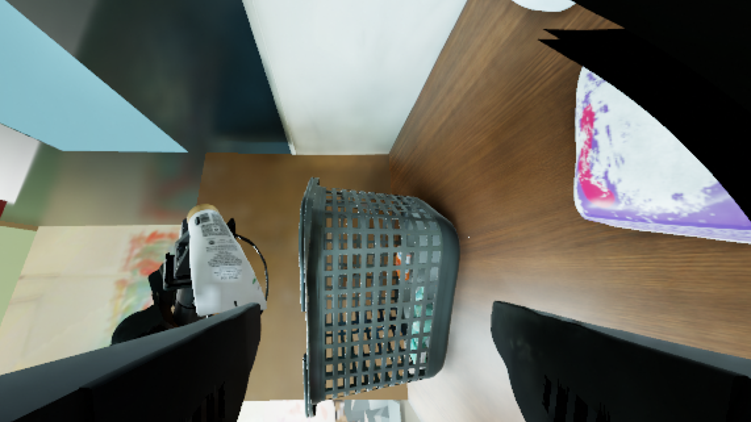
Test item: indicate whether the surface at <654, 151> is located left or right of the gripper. right
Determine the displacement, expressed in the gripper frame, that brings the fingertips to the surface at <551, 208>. 205 mm right / 12 mm up / 169 mm forward
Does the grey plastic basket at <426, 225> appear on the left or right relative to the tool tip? right
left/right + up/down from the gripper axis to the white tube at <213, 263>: 171 mm left / 59 mm down
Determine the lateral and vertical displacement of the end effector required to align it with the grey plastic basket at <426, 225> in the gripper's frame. 125 mm right / 46 mm down
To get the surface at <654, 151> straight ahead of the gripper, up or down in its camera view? up
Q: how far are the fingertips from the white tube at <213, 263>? 266 mm
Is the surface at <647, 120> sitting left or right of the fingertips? right
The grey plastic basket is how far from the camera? 421 mm
